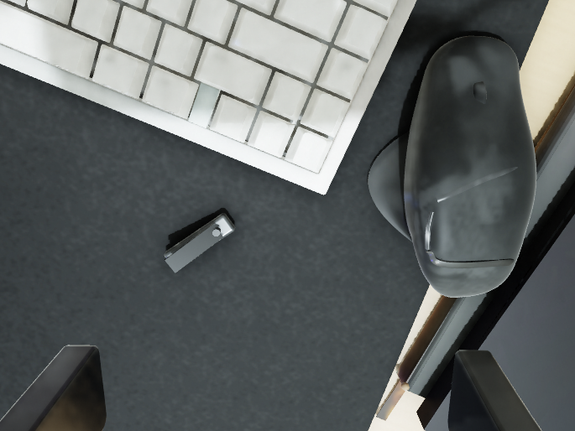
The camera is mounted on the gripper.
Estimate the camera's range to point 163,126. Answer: 237mm
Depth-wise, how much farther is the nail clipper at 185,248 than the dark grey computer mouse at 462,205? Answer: 39mm
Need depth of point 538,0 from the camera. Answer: 242mm
